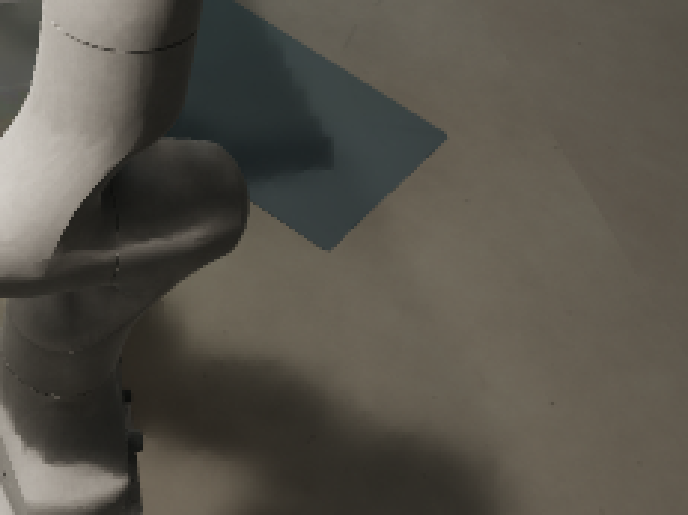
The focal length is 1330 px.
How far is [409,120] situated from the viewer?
267.7 cm

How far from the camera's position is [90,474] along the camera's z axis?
1193mm

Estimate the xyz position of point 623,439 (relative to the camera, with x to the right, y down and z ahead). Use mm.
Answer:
(457, 304, 2383)

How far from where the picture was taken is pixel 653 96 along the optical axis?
2.934 metres

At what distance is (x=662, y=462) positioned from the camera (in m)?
2.379

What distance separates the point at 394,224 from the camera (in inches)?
98.78

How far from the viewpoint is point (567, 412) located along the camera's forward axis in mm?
2379

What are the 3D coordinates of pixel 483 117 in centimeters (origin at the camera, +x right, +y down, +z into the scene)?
(26.7, -27.8, 274.8)

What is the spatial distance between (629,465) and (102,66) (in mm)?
1664

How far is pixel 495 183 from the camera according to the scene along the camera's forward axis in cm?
265.0

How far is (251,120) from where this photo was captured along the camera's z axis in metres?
2.551

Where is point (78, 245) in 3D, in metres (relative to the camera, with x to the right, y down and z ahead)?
(-0.197, -0.009, 0.980)

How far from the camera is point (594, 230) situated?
2.653m
